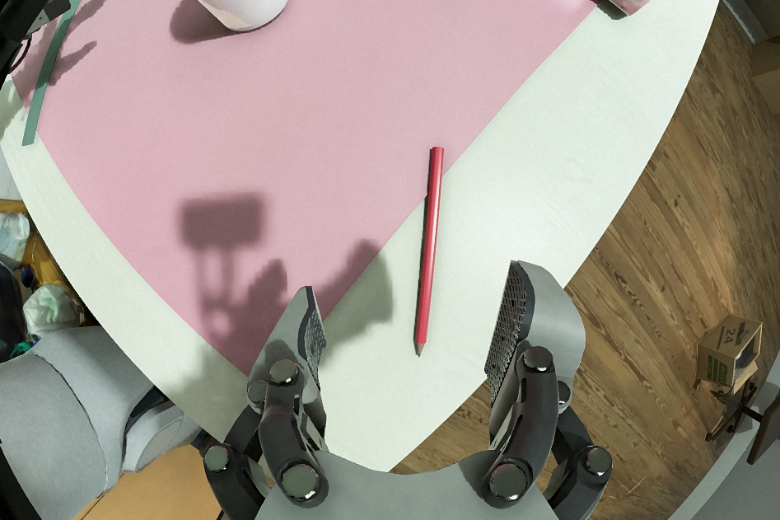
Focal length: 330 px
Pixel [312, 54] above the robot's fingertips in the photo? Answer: yes
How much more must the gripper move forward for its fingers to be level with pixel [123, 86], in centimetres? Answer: about 17.2 cm
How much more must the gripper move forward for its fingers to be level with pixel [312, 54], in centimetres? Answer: about 17.4 cm
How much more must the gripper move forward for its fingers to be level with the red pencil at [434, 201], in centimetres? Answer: about 10.6 cm
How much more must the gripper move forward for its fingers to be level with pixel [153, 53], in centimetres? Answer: about 18.9 cm
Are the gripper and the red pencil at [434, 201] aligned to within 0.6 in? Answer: no
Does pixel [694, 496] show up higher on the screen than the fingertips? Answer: no
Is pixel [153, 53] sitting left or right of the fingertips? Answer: left
